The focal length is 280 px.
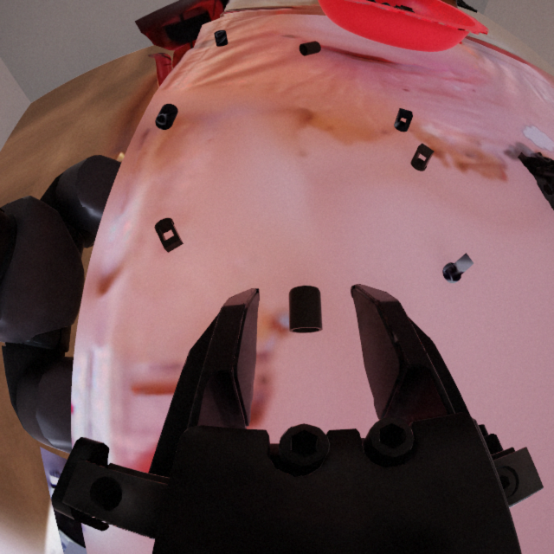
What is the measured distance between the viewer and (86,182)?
23.4cm

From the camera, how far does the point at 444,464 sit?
0.068ft

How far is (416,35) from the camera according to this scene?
0.641 ft

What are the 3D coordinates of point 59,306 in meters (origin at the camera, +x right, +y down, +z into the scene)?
(-0.194, 0.027, 0.194)

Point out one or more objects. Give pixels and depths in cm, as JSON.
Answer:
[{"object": "dark hollow cylinder", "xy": [302, 318], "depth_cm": 11.5}, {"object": "dark block", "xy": [177, 241], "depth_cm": 14.2}, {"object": "small black cylinder", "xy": [170, 112], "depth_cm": 18.0}]

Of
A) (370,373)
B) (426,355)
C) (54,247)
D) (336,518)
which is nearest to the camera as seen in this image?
(336,518)

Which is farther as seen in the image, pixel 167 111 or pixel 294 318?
pixel 167 111

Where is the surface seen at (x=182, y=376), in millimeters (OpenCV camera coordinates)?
(-23, 24, 63)

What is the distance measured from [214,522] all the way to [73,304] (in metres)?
0.275

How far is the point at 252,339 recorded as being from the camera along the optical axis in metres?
0.085

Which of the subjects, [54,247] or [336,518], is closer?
[336,518]

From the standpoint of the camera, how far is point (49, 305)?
18.1cm

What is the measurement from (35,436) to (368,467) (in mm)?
283

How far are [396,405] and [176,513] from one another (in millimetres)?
61

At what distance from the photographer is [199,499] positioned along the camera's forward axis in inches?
0.77

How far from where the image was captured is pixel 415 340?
0.198 ft

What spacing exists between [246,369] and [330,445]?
47 millimetres

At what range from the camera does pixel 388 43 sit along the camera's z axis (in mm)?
231
